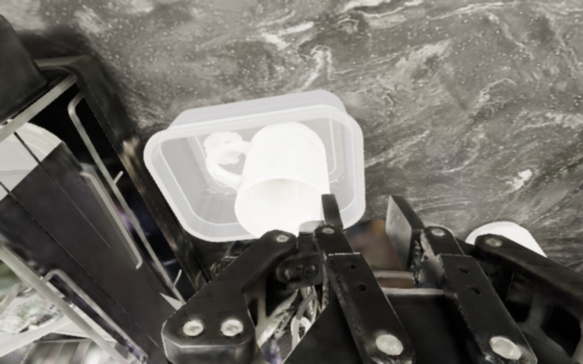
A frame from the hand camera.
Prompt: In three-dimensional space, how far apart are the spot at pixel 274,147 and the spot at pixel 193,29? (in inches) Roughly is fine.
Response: 5

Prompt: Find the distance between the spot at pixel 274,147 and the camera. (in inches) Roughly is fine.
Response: 10

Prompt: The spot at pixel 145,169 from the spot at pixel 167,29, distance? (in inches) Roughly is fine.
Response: 6

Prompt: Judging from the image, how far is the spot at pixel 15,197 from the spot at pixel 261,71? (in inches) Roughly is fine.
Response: 8

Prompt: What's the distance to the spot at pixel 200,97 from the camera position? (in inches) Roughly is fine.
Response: 12

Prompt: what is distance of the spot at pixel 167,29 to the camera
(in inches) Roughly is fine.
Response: 10

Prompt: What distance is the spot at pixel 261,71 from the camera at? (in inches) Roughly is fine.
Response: 11

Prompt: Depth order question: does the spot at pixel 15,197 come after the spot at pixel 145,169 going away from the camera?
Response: Nope

